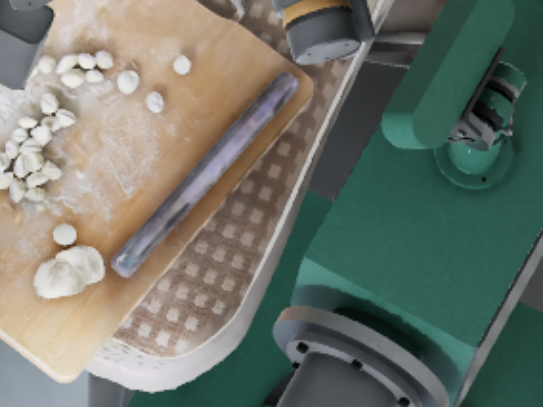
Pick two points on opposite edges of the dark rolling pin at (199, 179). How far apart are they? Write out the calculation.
Actual size ≈ 26.7 cm
Opposite edges: (116, 272), (293, 76)
Size in pixels = √((293 - 116)² + (272 - 76)²) = 264 px
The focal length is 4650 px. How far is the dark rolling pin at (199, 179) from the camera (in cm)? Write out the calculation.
Distance from the camera = focal length × actual size / size in pixels = 4650 × 26.7 / 264 = 470.3 cm
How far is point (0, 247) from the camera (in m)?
4.514
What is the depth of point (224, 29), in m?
4.598
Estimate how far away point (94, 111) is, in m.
4.565
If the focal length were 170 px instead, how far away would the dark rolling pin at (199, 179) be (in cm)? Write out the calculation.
Distance from the camera = focal length × actual size / size in pixels = 170 × 26.7 / 264 = 17.2 cm
